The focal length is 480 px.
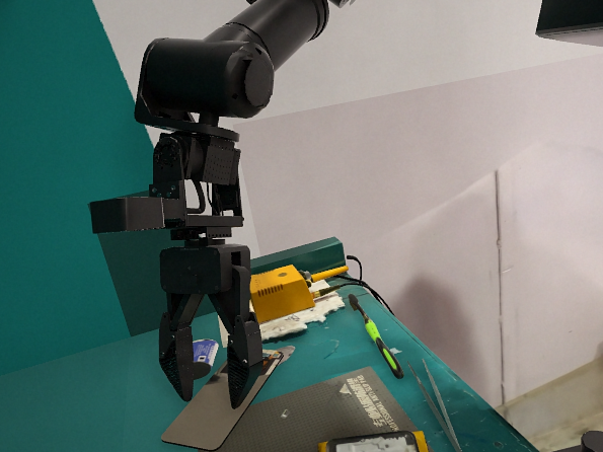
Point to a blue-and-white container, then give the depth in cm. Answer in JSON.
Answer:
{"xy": [205, 351], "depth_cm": 58.2}

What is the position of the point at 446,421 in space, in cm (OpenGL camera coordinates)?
(13.2, -17.8, -43.4)

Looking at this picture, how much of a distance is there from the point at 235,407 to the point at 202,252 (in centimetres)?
16.3

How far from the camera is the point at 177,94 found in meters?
0.49

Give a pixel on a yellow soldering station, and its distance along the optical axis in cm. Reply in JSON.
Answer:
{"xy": [283, 292], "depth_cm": 64.2}

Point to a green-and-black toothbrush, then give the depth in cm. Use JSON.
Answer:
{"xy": [377, 339], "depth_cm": 56.2}

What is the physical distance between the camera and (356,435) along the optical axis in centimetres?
43.7

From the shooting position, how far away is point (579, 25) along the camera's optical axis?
9.2 cm

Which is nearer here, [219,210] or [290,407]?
[290,407]

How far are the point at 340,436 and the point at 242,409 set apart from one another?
0.11 meters

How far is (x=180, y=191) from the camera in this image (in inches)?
17.88

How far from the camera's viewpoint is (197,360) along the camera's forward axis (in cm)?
56.4

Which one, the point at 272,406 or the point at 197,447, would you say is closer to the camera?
the point at 197,447

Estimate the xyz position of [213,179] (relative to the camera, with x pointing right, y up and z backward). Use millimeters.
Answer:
(-92, 48, -501)

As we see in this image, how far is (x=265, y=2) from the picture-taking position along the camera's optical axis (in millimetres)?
545

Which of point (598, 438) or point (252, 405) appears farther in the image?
point (598, 438)

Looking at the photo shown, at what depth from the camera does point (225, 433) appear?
466 mm

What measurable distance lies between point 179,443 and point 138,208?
23.4 cm

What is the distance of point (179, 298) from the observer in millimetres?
523

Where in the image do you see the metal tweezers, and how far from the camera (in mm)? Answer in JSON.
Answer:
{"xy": [449, 433], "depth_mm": 411}

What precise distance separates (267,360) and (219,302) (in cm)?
12.2
